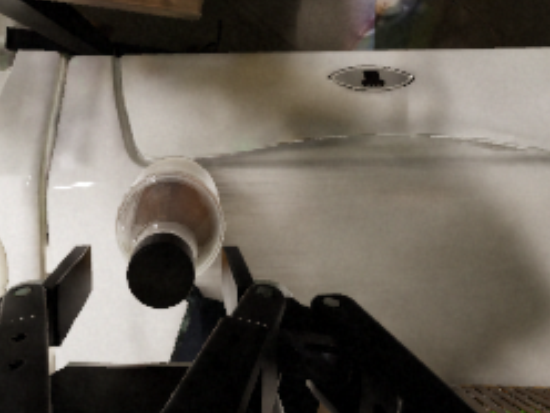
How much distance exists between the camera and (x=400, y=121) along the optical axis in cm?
38.2

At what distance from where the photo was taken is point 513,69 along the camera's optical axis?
1.449ft

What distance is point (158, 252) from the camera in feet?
0.449

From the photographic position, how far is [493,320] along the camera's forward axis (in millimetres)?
444

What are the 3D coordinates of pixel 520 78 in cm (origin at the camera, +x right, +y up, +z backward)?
(25.3, 15.5, -44.0)

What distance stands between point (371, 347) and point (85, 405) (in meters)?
0.064

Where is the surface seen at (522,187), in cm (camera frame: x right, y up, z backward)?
(22.0, 3.2, -40.5)

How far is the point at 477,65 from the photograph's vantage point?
43.3cm

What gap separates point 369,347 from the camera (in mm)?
94

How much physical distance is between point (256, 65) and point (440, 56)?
21.4 centimetres

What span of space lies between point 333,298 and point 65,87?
1.135ft

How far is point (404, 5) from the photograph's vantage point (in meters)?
1.235

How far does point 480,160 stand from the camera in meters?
0.402
